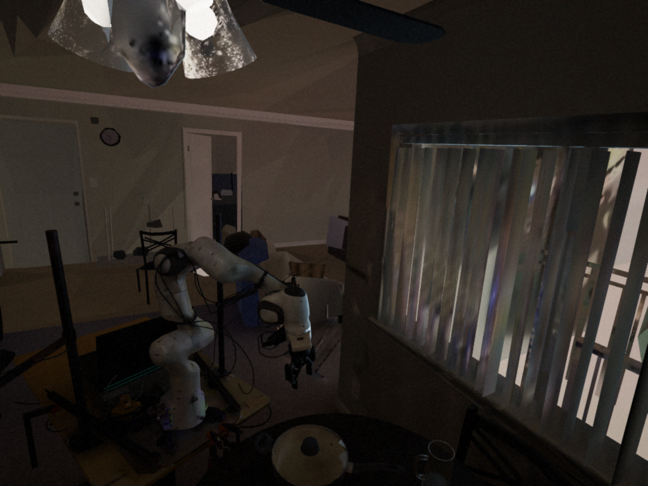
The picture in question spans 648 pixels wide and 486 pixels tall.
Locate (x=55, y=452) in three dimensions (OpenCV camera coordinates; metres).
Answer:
(-1.624, 1.268, 2.143)

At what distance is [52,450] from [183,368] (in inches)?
64.02

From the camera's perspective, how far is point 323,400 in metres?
2.728

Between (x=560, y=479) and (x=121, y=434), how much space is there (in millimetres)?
1543

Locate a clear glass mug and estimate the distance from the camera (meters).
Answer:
(438, 464), 1.156 meters

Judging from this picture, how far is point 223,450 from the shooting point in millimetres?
1446

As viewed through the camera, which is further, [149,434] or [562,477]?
[149,434]

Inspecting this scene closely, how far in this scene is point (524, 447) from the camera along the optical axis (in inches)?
50.95

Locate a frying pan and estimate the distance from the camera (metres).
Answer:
(353, 467), 1.212 metres

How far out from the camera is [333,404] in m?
2.701

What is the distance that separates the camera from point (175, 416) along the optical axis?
1.354m

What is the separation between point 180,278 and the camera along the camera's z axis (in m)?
1.303

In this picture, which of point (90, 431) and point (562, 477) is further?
point (90, 431)

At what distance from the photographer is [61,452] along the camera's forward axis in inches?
84.64

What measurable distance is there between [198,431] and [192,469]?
94.9cm

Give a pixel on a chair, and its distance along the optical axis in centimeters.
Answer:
(467,431), 142.4 centimeters

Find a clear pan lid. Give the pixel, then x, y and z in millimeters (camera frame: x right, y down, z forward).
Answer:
(319, 453), at (-16, 723, 1219)

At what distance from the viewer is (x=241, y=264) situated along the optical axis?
1.235 metres

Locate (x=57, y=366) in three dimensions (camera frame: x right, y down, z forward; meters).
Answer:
(-1.333, 0.616, 1.775)

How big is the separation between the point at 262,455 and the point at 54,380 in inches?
43.71

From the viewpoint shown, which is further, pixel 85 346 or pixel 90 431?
pixel 85 346
